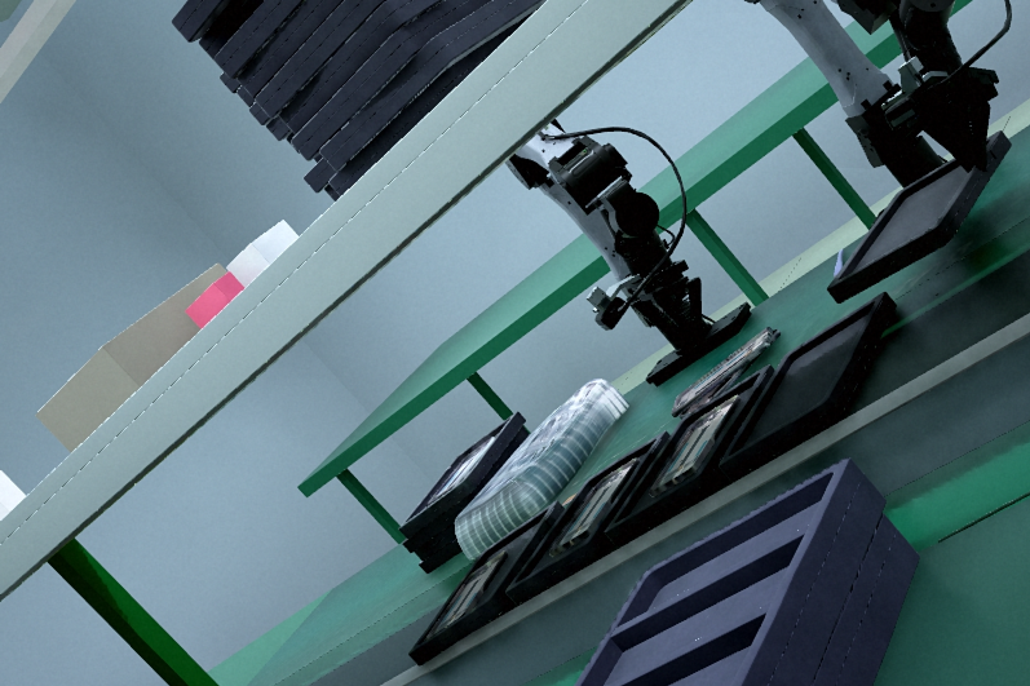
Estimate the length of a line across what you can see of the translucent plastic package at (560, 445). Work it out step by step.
True size ~ 35.0 cm
Edges: (465, 555), (613, 386)
Apparent size = sqrt((613 - 465)**2 + (555 - 386)**2) = 225 px
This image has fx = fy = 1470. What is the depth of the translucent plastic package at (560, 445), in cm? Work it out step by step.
Depth = focal length * true size / apparent size = 1470 * 35.0 / 225 = 228.7 cm
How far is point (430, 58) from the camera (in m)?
1.111
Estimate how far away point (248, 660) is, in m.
2.962
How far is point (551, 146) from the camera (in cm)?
198.0
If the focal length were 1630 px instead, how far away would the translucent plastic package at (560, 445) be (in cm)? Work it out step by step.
Depth = focal length * true size / apparent size = 1630 * 35.0 / 225 = 253.6 cm
